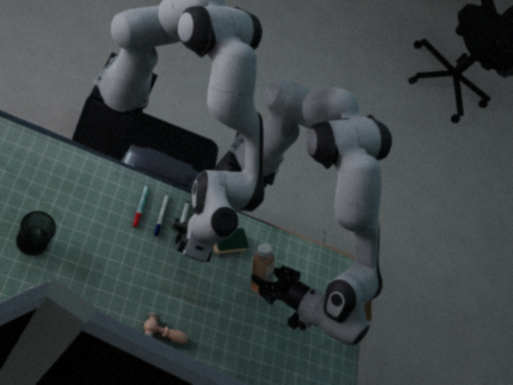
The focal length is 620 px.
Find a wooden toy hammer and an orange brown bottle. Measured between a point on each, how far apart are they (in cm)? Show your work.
Wooden toy hammer: pixel (182, 339), depth ≈ 168.3 cm
Orange brown bottle: pixel (262, 266), depth ≈ 171.6 cm
Difference across the image ≈ 29.0 cm
Depth difference = 171.6 - 168.3 = 3.3 cm
Straight-line distance = sqrt(difference across the image^2 + depth difference^2) = sqrt(29.0^2 + 3.3^2) = 29.2 cm
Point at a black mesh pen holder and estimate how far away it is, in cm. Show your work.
Pixel: (33, 238)
Edges: (28, 255), (43, 211)
Size in the image = sqrt((43 - 28)^2 + (255 - 211)^2) = 46 px
Real size ≈ 12.8 cm
Depth = focal length * real size / size in the image = 620 * 12.8 / 46 = 172.5 cm
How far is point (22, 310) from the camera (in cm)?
56.0
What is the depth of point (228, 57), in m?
1.420
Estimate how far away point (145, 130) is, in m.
2.696
